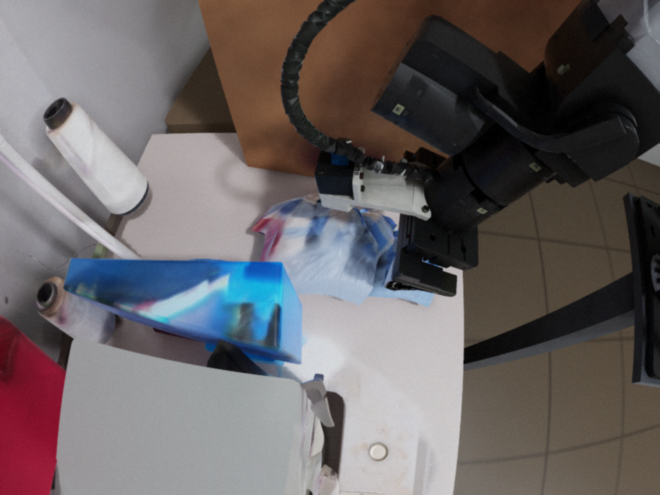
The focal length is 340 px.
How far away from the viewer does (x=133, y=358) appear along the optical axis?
187 mm

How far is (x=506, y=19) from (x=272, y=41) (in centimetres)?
22.1

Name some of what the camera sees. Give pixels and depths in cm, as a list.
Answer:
- white thread cone [73,136]: 28.0 cm
- light grey boxy machine [239,412]: 17.5 cm

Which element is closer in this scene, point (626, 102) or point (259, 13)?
point (626, 102)

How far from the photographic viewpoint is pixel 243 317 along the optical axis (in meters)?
0.228

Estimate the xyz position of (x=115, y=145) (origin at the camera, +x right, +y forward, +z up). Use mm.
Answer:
(-269, 350, 127)

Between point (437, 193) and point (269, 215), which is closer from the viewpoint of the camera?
point (437, 193)

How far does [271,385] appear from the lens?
7.17 inches

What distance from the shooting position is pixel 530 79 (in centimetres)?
16.3

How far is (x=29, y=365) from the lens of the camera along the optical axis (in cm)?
19.6

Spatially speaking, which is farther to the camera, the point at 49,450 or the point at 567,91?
the point at 49,450

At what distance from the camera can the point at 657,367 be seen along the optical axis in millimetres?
187

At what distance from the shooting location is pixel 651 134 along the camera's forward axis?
0.342 feet

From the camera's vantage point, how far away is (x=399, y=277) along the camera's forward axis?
257 millimetres

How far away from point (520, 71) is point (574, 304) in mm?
355

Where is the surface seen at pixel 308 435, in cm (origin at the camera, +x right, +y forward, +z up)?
(-1.9, 25.9, -16.2)

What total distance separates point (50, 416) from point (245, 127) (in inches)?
15.74
